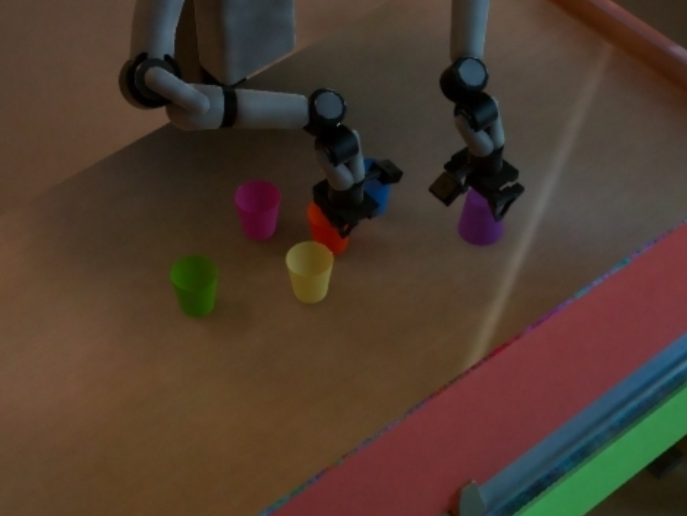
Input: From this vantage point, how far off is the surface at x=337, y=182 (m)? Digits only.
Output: 2.56
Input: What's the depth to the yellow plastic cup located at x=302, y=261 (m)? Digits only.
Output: 2.68
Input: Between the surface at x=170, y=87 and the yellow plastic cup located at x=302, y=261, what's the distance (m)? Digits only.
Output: 0.43
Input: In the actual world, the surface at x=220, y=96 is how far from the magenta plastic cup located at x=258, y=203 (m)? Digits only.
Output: 0.36
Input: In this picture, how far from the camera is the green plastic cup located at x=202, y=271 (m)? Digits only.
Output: 2.66
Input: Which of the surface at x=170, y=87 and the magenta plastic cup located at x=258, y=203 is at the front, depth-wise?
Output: surface at x=170, y=87
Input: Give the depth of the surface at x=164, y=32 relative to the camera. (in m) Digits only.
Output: 2.42
